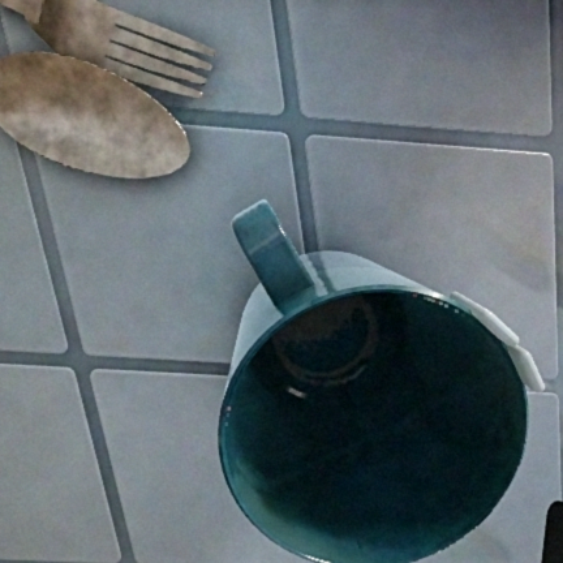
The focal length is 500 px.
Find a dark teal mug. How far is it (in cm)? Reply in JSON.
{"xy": [424, 455], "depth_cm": 17.2}
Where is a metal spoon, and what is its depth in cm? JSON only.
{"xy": [98, 137], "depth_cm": 20.2}
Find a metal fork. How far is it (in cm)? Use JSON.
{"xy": [91, 38], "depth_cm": 19.6}
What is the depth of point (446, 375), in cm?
17.7
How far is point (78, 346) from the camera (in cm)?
22.6
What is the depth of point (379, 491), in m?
0.168
